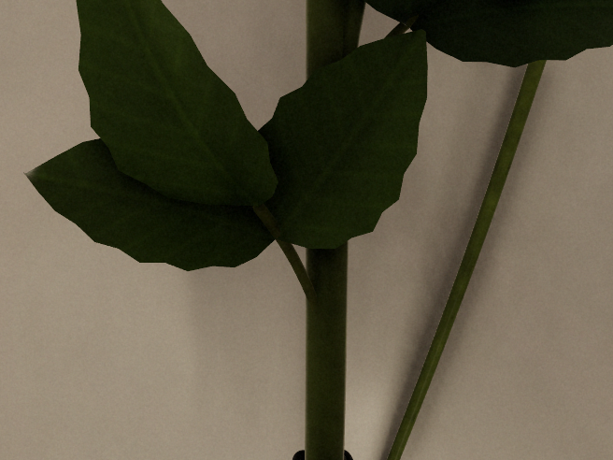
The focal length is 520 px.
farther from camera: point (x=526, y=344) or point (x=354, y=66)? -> point (x=526, y=344)
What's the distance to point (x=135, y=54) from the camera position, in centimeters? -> 5.6
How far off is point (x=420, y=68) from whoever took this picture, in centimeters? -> 6.1
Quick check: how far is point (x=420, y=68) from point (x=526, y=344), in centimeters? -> 15.9
